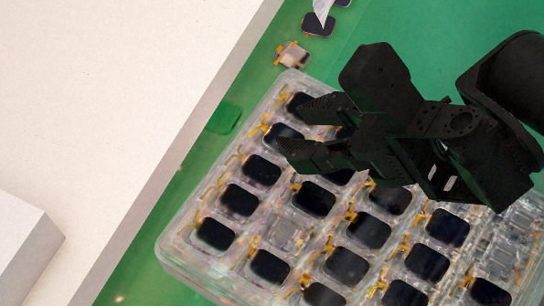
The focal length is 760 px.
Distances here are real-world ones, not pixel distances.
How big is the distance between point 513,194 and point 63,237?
383 mm

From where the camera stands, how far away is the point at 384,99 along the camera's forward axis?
0.64 meters

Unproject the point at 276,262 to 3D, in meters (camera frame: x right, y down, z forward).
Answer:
(0.005, 0.120, 0.834)

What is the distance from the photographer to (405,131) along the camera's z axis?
0.66m

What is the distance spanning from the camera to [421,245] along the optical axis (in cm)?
83.4

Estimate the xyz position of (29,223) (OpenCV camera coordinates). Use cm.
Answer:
(-14.5, 4.2, 45.6)

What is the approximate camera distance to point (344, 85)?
0.64 m

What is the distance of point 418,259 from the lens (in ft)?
2.71

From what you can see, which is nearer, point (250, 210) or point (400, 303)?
point (400, 303)

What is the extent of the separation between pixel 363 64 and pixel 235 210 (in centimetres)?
29.6

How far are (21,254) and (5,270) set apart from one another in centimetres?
1.4

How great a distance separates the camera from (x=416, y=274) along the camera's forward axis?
81.9 cm

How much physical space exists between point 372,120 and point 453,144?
0.409ft

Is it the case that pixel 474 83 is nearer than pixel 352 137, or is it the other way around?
pixel 474 83

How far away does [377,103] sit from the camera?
0.64m

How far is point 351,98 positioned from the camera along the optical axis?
653mm

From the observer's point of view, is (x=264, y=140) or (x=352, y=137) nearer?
(x=352, y=137)
